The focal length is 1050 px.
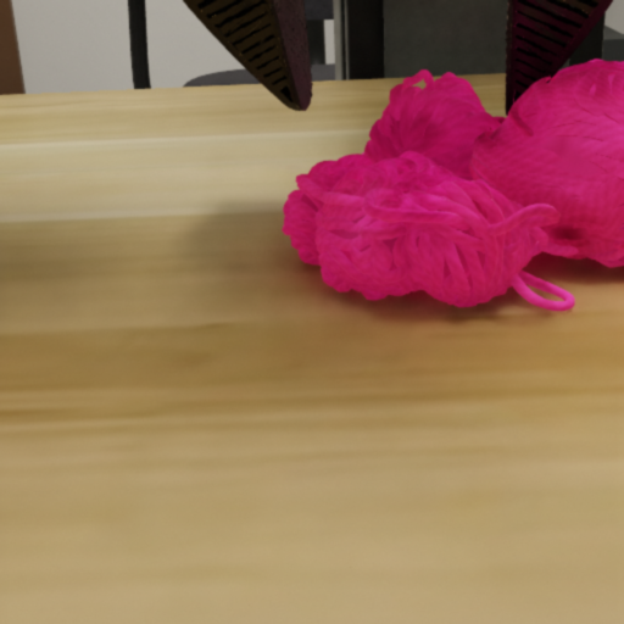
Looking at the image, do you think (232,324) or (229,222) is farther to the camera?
(229,222)

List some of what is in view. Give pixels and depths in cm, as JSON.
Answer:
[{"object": "loose tangled pink yarn", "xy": [349, 219], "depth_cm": 23.7}]

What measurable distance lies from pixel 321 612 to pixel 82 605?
0.03 metres

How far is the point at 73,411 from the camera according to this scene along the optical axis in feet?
0.65

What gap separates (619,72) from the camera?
0.843ft

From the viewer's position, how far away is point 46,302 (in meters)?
0.25

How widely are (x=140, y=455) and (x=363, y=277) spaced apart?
7.3 centimetres

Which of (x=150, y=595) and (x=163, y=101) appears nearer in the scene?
(x=150, y=595)

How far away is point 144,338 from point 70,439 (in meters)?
0.04

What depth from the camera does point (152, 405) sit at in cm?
20.0

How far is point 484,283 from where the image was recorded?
228mm

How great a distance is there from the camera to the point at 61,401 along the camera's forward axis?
203 millimetres

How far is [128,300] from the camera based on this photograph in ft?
0.81

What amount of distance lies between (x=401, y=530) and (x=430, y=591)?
15 millimetres

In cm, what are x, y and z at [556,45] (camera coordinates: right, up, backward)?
(5.9, 6.4, -25.4)

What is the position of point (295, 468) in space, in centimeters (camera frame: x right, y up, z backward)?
(-0.3, -2.6, -17.7)

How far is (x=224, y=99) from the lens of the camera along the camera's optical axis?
1.478ft

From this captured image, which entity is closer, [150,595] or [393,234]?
[150,595]
